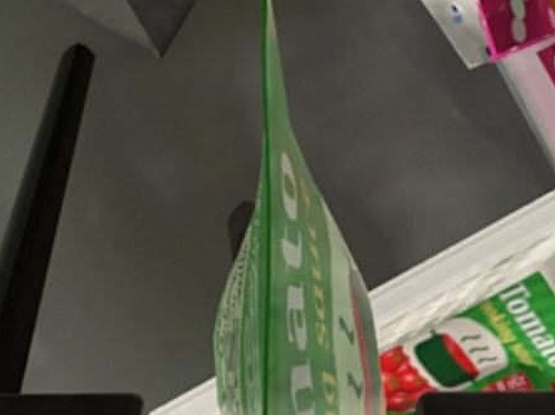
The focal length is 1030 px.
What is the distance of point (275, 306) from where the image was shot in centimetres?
14.2

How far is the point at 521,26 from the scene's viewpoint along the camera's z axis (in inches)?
38.56

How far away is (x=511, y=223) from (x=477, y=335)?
21.5cm

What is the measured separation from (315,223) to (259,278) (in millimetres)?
30

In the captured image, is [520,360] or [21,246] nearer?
[520,360]

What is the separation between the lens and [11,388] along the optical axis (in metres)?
0.854

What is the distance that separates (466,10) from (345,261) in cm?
88.4

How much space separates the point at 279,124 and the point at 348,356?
2.16 inches

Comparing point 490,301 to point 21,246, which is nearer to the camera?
point 490,301

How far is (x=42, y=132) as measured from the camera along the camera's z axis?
43.41 inches

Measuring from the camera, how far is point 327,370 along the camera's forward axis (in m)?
0.172

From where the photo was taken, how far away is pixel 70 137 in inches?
43.30

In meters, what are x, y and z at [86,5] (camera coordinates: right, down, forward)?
(-0.213, -0.225, 1.152)

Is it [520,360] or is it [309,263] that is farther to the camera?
[520,360]

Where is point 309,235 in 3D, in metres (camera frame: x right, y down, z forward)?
(0.005, 0.005, 0.171)

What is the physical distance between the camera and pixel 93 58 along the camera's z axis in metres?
1.219

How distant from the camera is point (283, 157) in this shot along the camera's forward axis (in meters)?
0.155

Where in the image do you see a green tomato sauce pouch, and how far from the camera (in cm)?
(307, 278), 16.6 cm
